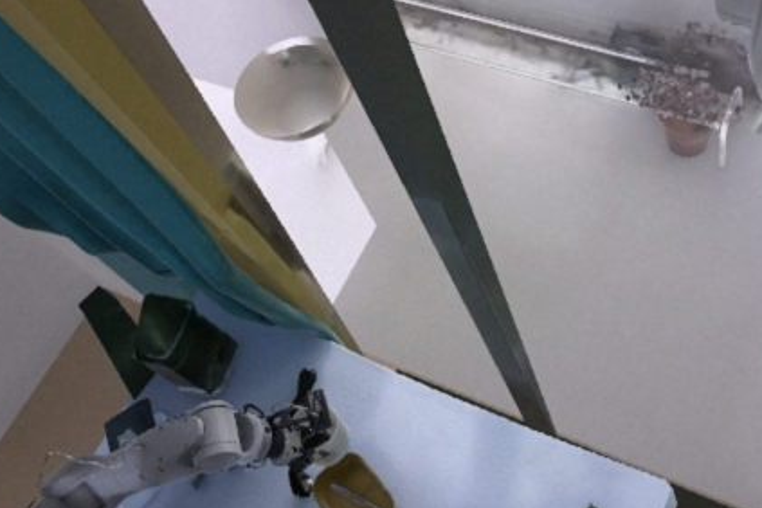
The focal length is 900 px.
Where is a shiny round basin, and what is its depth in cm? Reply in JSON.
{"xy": [301, 99], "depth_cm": 259.9}
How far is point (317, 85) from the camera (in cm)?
261.5
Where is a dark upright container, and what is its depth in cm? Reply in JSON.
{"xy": [163, 319], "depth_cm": 187.4}
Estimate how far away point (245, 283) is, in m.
1.66
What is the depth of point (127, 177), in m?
1.38
